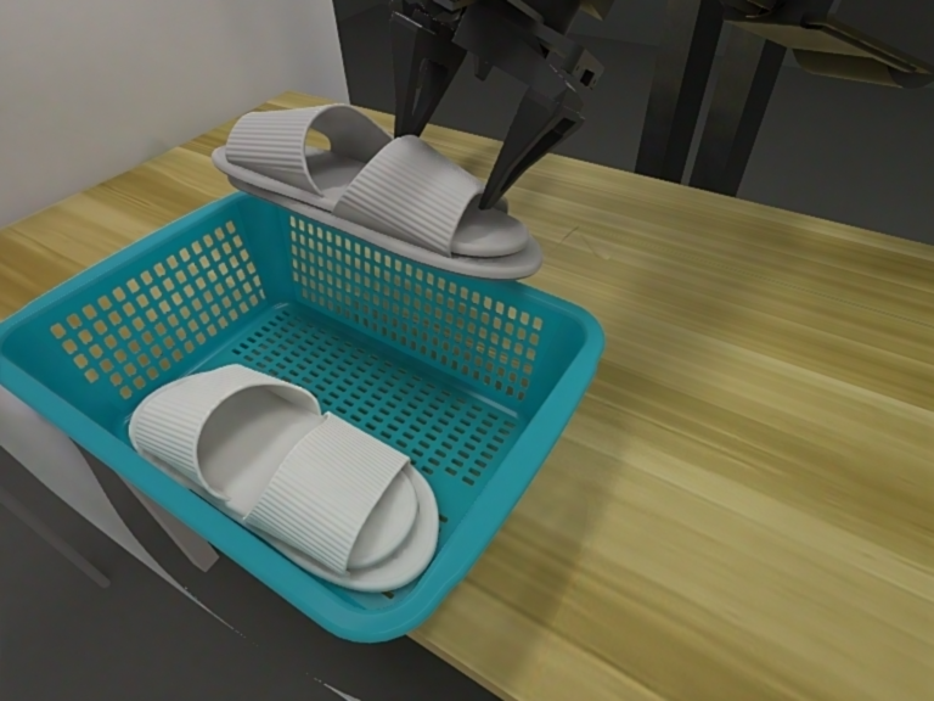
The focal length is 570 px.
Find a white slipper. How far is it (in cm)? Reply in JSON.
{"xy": [322, 463], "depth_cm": 35.7}
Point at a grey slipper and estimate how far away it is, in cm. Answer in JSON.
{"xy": [384, 213], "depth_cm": 34.0}
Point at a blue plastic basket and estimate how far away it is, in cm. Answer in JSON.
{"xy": [558, 377], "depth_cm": 40.4}
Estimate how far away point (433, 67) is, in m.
0.36
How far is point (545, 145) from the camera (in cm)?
34.7
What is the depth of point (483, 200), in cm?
34.5
